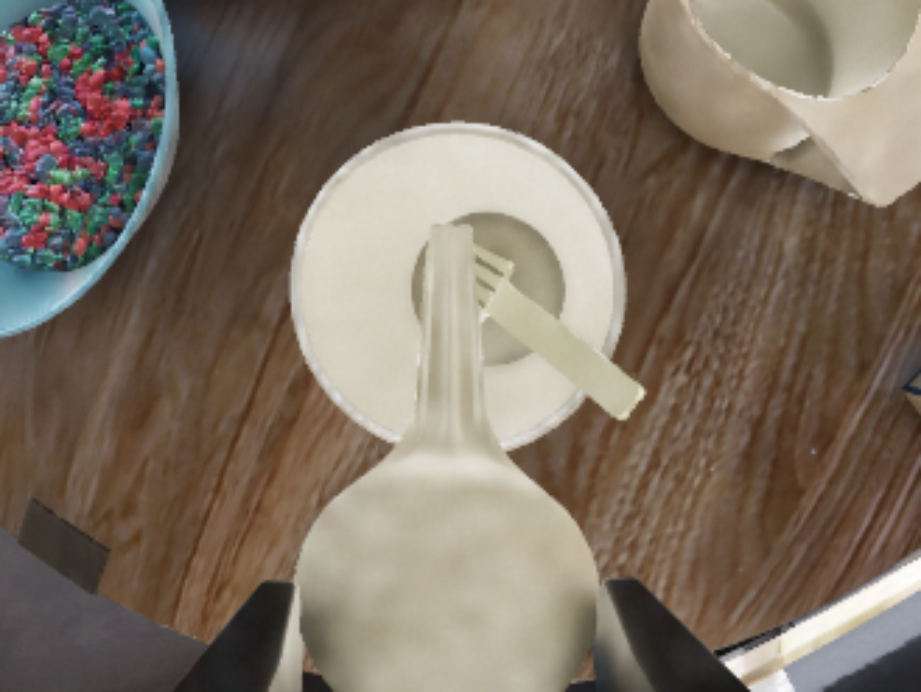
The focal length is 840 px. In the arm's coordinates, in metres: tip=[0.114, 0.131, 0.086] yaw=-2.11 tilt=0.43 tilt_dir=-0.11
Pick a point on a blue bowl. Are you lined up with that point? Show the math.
Blue bowl: pixel (43, 93)
Spot straight below the gripper: (509, 417)
Offset right in the picture ≈ -0.205 m
Offset up in the picture ≈ 0.129 m
Picture right, in the arm's axes = (cos(yaw), sin(yaw)) = (cos(-2.11), sin(-2.11)) = (-0.513, -0.858)
Picture up, in the arm's axes = (-sin(yaw), cos(yaw)) = (0.858, -0.513)
Move = offset right * picture right + offset up * picture up = -0.205 * (-0.513, -0.858) + 0.129 * (0.858, -0.513) = (0.216, 0.110) m
Target = tip + move = (0.114, 0.131) + (0.216, 0.110) = (0.330, 0.241) m
Length of the move = sqrt(0.216^2 + 0.110^2) = 0.242 m
Lined up (within 0.02 m)? 0.242 >= 0.02, so no
